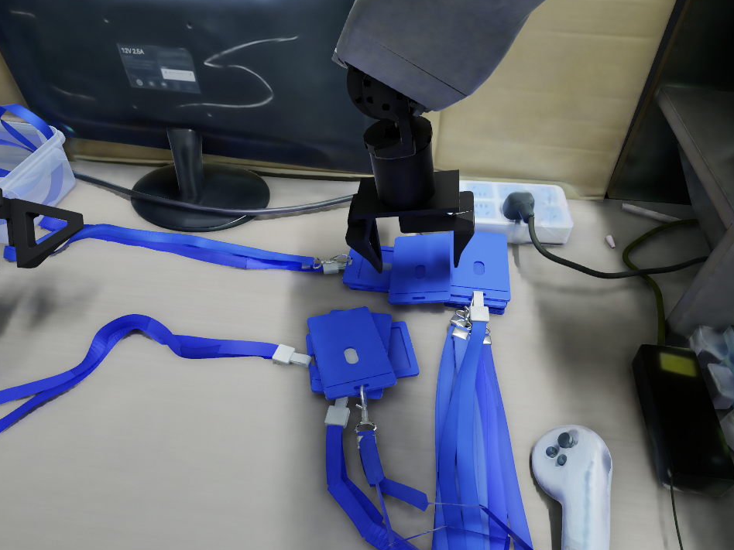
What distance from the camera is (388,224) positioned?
0.666 meters

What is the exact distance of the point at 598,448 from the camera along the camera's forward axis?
15.36 inches

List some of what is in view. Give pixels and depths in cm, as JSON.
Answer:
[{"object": "blue lanyard", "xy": [130, 232], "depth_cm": 64.0}, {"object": "black power adapter", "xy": [680, 451], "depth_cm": 41.5}, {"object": "white hand controller", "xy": [569, 459], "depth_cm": 40.2}]

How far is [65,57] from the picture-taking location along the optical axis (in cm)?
59.3

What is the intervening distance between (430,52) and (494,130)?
390mm

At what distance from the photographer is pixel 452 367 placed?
1.649ft

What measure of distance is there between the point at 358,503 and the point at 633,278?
0.419 metres

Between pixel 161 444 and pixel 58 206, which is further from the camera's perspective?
pixel 58 206

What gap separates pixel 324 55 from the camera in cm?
53.3

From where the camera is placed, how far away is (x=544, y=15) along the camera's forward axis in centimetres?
55.0

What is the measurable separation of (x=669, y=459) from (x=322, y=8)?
20.64 inches

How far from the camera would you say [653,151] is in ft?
2.114

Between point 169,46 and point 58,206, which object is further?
point 58,206

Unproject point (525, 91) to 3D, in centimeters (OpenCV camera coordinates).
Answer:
(19.5, -22.6, 61.1)

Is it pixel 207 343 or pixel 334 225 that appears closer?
pixel 207 343

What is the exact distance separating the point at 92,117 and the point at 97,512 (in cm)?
48.5

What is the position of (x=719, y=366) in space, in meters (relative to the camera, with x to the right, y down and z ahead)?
(0.333, 0.086, 0.470)

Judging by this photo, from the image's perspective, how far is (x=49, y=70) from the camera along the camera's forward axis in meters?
0.615
